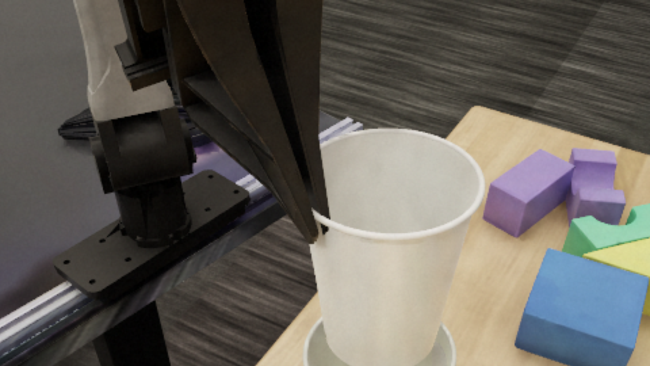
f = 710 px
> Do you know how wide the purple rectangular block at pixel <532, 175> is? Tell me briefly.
5 centimetres wide.
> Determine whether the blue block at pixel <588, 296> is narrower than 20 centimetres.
yes
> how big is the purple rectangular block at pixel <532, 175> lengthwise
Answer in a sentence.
I'd put the purple rectangular block at pixel <532, 175> at 9 centimetres.
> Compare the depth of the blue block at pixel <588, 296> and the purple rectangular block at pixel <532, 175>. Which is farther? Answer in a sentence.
The more distant is the purple rectangular block.
